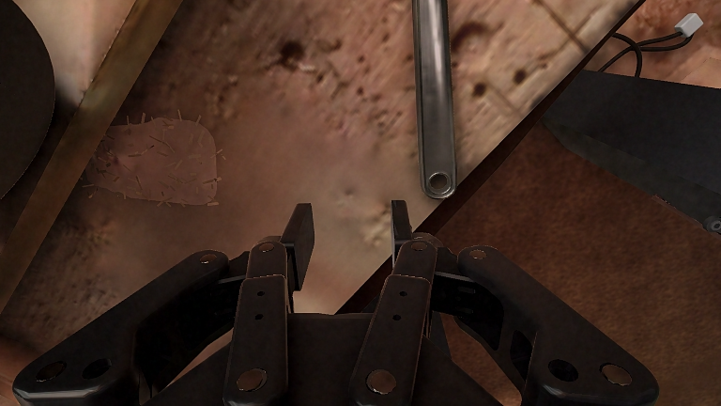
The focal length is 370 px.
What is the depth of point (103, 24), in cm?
14.9
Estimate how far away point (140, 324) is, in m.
0.10
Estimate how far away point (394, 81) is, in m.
0.21
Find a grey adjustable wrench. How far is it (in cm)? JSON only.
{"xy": [431, 160], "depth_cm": 22.6}
